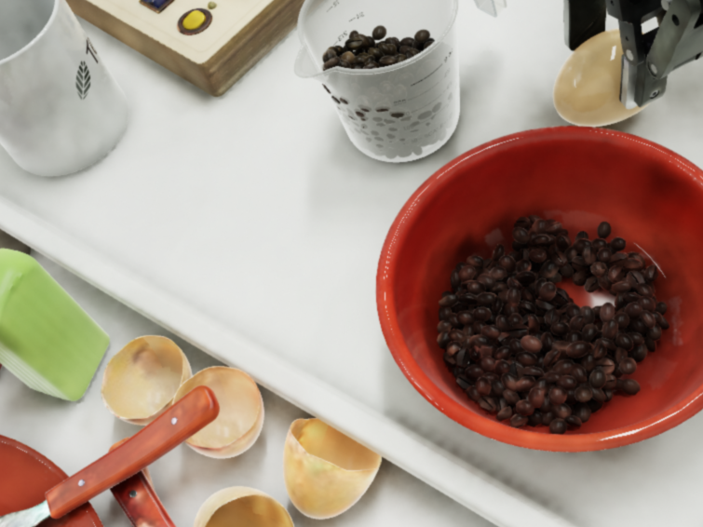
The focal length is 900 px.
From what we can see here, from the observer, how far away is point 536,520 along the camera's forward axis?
366 millimetres

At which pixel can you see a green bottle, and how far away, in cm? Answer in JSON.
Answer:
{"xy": [66, 349], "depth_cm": 46.0}

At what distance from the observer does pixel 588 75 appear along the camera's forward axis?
0.461 m

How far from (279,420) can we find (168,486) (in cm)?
6.4

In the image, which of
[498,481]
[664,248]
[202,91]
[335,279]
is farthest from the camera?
[202,91]

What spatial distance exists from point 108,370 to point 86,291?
83mm

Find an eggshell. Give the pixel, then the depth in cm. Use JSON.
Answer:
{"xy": [155, 380], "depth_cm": 47.0}

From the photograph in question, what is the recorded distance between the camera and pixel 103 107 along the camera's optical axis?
21.60 inches

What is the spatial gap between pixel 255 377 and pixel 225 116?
0.654ft

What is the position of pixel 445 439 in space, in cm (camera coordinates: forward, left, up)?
(42.0, -4.4, -8.3)

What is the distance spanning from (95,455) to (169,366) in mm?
59

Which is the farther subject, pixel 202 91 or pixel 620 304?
pixel 202 91

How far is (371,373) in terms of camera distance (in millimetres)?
446

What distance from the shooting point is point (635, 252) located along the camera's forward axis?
43.7 centimetres

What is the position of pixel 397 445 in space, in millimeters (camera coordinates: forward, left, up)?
(396, -20, -80)

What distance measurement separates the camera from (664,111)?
493 mm

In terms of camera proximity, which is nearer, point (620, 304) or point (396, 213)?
point (620, 304)

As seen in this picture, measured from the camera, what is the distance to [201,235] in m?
0.516

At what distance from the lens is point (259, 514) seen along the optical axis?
1.376 ft
